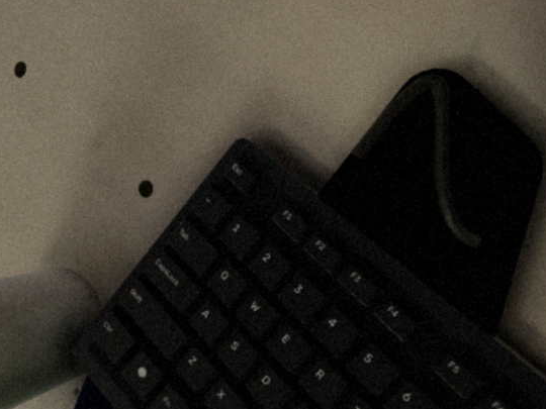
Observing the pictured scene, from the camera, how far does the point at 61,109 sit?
27.1cm

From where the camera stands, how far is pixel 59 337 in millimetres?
226

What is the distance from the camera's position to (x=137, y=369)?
0.695ft

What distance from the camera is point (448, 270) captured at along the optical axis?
0.183 m

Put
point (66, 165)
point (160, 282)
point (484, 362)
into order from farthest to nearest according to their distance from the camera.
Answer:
1. point (66, 165)
2. point (160, 282)
3. point (484, 362)

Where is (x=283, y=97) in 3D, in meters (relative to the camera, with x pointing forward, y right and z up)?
(0.221, 0.005, 0.053)

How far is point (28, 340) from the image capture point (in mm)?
210

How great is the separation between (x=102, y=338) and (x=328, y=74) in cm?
16.9

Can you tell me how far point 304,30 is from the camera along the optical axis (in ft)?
0.712

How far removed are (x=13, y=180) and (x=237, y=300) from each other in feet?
0.602

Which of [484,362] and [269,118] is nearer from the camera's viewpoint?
[484,362]

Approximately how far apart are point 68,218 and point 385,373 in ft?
0.655

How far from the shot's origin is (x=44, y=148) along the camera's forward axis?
276 millimetres

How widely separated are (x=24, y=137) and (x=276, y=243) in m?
0.190

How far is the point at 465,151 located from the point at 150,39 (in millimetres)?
176

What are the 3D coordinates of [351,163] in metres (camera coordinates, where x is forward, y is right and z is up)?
(0.197, 0.034, 0.018)

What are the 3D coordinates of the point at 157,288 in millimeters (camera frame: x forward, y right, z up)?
(219, -57, -41)

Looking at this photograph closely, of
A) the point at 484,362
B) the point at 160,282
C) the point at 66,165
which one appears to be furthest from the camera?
the point at 66,165

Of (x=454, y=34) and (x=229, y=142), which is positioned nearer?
(x=454, y=34)

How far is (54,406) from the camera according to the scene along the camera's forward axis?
272 millimetres

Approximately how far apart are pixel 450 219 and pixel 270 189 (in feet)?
0.254

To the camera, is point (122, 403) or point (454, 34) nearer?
point (454, 34)

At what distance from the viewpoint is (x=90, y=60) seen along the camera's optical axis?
0.264m
